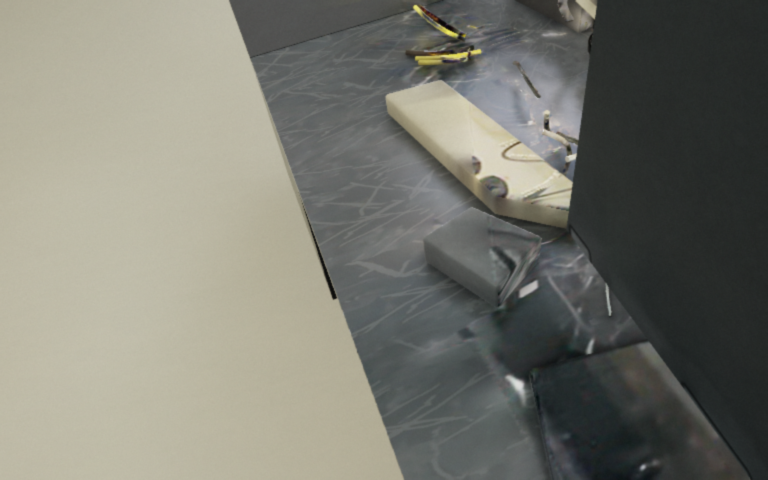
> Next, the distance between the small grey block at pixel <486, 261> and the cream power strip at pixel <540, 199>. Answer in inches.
4.1 inches
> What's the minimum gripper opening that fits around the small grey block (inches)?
3.7 inches
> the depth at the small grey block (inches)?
24.0 inches
